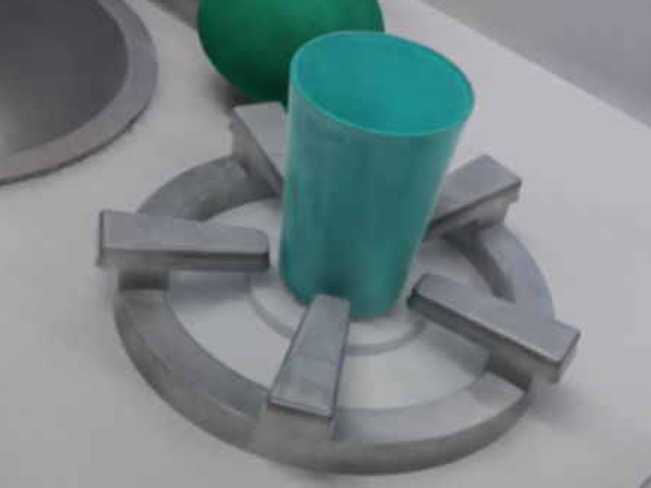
Distance from the point at (531,302) to the teal cup at (380,200) in cm? Round it.
It's about 8 centimetres.
What is the depth value of the teal cup at (380,200) in cm? Round it.
33 centimetres, roughly.
Has the point at (102,417) got more than 15 centimetres of space between it and the camera? Yes or no?
Yes.
What distance separates the point at (531,302) from the camera in cm? Round it.
The depth is 38 centimetres.
Estimate how far from the lens the point at (545,292) is. Answer in cm. Round it.
38 centimetres.
How far is it from the point at (102,417) over to the point at (545,292) in cm? Round it.
14 centimetres or so.
Compute the depth of the point at (234,373) in camera coordinates. Answer in cm. Round it.
About 33 centimetres.
